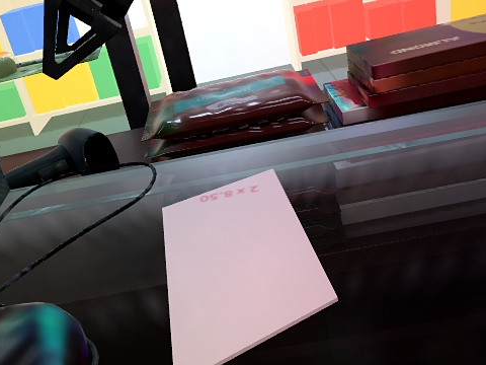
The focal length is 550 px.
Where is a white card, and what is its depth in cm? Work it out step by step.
Location: (219, 264)
Edges: (168, 298), (303, 229)
Size in pixels = √((303 − 168)² + (298 − 229)²) = 152 px
Physical size ≈ 7.6 cm
Depth = focal length × physical size ÷ size in pixels = 550 × 7.6 ÷ 152 = 27.5 cm
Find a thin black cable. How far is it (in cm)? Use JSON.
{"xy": [3, 286], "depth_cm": 28.2}
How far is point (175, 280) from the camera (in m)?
0.260
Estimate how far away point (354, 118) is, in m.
0.398
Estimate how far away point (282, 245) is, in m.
0.266
